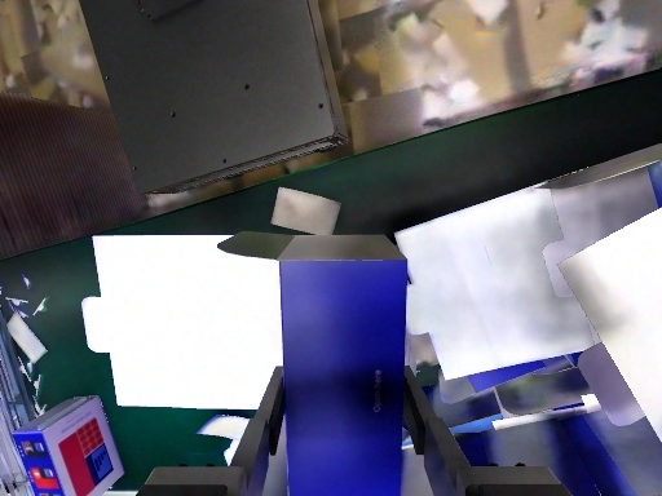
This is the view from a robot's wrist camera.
<question>the empty box at column 503, row 313 further than 520 millimetres from cam</question>
<answer>no</answer>
<question>Work out how far the white paper slip at column 308, row 207 is from the camera's viewpoint. I need it in millimetres.</question>
<answer>The white paper slip at column 308, row 207 lies at roughly 352 millimetres from the camera.</answer>
<question>Depth reading at pixel column 338, row 262 (millimetres)?</question>
<answer>The depth of pixel column 338, row 262 is 145 millimetres.</answer>
<question>Ranking pixel column 529, row 113 and pixel column 277, row 315 by distance from the camera, which comes out farther?</question>
<answer>Ranking pixel column 529, row 113 and pixel column 277, row 315 by depth, the farther comes out as pixel column 529, row 113.</answer>
<question>Is pixel column 180, row 291 further back in the scene than pixel column 398, row 282?</question>
<answer>yes</answer>
<question>Is the camera closer to pixel column 371, row 225 than to pixel column 600, row 275?</question>
<answer>no</answer>
